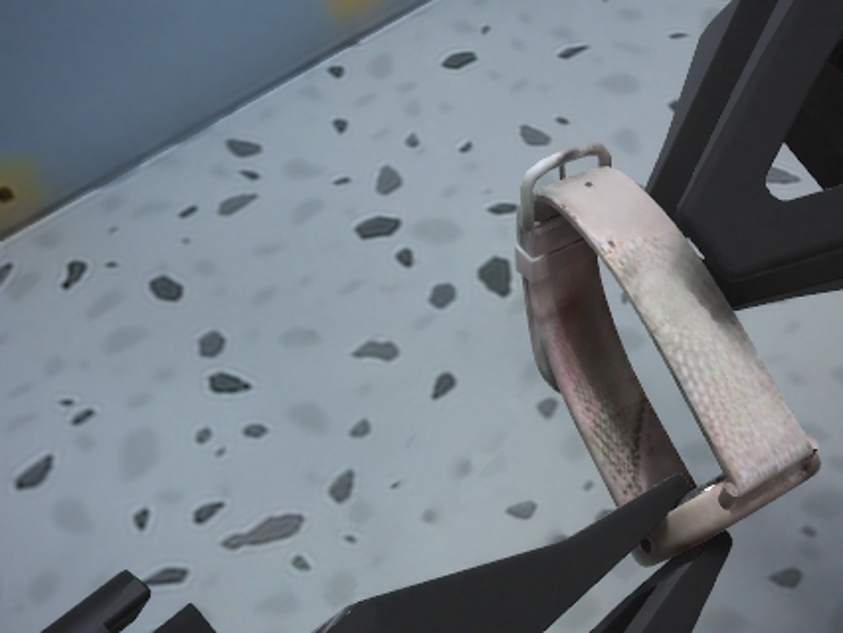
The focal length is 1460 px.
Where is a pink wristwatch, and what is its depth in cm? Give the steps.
Position in the image: (699, 317)
Endpoints: (531, 168), (737, 522)
Apparent span = sqrt((737 - 531)^2 + (522 - 168)^2) = 410 px
Real span: about 7.0 cm
Distance from the camera = focal length * real span / apparent span = 1460 * 7.0 / 410 = 24.9 cm
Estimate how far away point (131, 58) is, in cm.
67.8
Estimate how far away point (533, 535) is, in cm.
52.3
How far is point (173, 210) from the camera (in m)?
0.679
